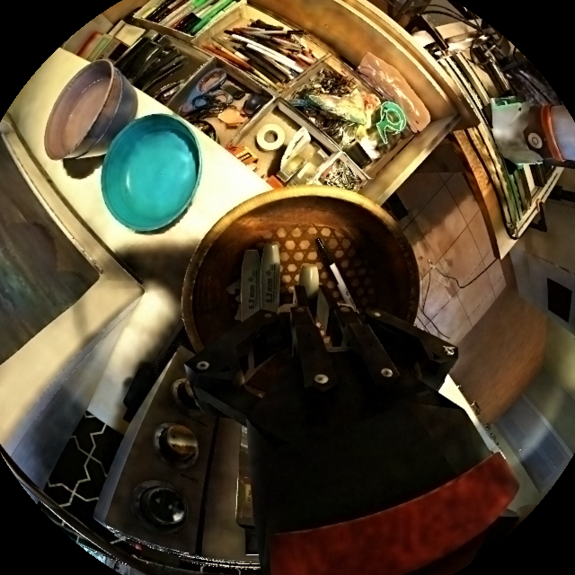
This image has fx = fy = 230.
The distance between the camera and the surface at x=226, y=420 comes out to 21.1 cm.
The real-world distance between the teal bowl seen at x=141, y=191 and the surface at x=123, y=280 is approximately 9.9 cm.
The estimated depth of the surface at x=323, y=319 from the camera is 15.2 cm.
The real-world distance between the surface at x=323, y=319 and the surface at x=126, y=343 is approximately 30.5 cm.
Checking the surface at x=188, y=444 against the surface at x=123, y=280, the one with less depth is the surface at x=188, y=444.
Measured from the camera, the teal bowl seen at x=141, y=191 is 20.1 cm away.
